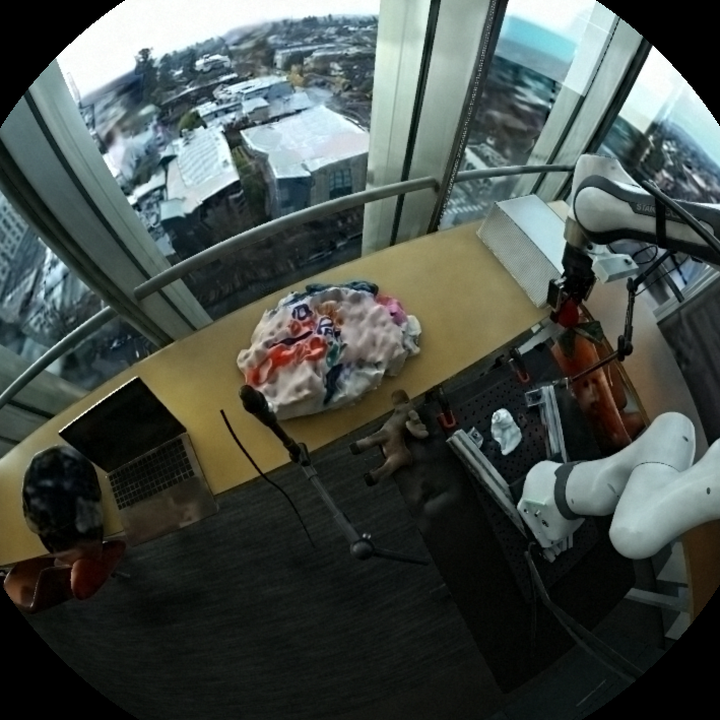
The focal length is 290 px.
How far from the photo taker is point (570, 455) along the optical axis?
0.666 metres

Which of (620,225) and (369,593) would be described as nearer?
(620,225)

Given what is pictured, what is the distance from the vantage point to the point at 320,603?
109.0cm

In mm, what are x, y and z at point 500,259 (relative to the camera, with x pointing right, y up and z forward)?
(494, 353, 913)

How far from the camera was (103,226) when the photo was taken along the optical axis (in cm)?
48.4

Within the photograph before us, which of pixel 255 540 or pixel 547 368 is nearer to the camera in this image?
pixel 547 368

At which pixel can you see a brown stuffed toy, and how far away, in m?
(399, 418), 0.635 m

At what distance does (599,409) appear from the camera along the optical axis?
76.4 centimetres

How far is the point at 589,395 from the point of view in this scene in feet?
2.677

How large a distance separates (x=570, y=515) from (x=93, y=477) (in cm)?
121.6

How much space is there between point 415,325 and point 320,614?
4.699ft

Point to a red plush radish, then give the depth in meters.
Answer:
[565,320], 0.502 meters

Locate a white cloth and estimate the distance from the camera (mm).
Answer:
(501, 435), 666 mm

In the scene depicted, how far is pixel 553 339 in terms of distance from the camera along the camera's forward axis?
1.637 metres

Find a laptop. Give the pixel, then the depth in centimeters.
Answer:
(136, 443), 59.6 centimeters

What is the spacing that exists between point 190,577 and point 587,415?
1.994 meters

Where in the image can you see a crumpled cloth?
(342, 388)

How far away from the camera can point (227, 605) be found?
1038mm

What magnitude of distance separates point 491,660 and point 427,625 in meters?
0.803

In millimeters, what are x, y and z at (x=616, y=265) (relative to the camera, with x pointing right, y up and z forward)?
(442, 160, 350)

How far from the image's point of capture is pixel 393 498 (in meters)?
1.311

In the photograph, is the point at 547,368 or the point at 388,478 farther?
the point at 388,478
